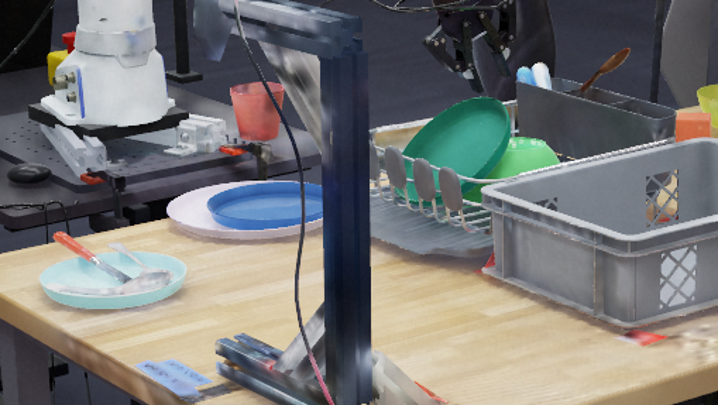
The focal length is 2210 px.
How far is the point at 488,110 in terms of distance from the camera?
117.91 inches

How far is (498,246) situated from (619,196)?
0.215 m

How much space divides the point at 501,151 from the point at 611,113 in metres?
0.214

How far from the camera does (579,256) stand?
8.701 ft

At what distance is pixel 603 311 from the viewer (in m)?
2.634

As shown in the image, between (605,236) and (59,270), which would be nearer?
(605,236)

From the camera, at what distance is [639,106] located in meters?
3.059

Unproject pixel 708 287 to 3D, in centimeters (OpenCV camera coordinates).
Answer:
(42.1, 10.2, 266.4)

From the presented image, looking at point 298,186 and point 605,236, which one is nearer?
point 605,236

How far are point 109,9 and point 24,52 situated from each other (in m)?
0.733

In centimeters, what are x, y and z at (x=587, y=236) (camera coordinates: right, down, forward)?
(27.2, 4.0, 263.0)

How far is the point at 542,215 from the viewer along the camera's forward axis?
2.696 meters

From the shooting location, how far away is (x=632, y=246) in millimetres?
2575

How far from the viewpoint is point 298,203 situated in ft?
10.272

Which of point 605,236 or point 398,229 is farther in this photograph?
point 398,229

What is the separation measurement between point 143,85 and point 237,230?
0.442 metres

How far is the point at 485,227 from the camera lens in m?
2.839
